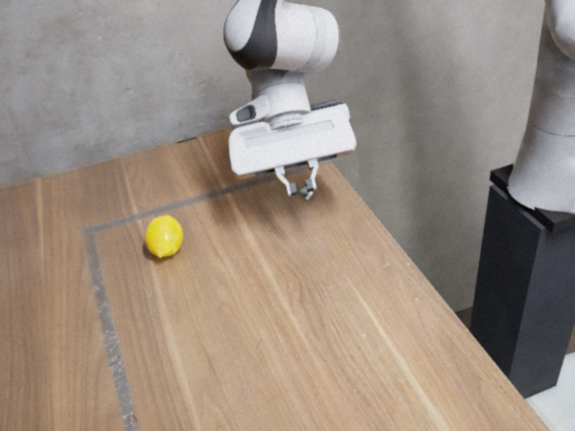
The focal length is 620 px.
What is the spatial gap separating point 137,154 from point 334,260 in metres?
0.54

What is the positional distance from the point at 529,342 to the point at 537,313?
8.1 cm

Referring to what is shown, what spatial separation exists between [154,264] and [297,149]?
0.31 m

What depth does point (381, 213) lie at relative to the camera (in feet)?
5.50

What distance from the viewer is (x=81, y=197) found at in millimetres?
1210

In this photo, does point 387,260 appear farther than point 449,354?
Yes

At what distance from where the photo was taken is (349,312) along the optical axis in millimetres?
916

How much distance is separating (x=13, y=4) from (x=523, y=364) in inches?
46.66

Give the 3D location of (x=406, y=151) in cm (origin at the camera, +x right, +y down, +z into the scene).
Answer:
(30.4, -16.4, 158.4)

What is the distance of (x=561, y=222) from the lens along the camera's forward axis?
1.01 meters

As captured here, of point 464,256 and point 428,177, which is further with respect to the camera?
point 464,256

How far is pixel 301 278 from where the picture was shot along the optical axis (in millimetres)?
981

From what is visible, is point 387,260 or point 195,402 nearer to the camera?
point 195,402

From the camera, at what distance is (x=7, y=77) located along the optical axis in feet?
3.80

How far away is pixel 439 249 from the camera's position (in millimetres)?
1839

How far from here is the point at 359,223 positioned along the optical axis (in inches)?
42.34

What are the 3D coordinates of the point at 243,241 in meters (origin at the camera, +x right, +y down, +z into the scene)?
(-0.075, 0.044, 1.065)
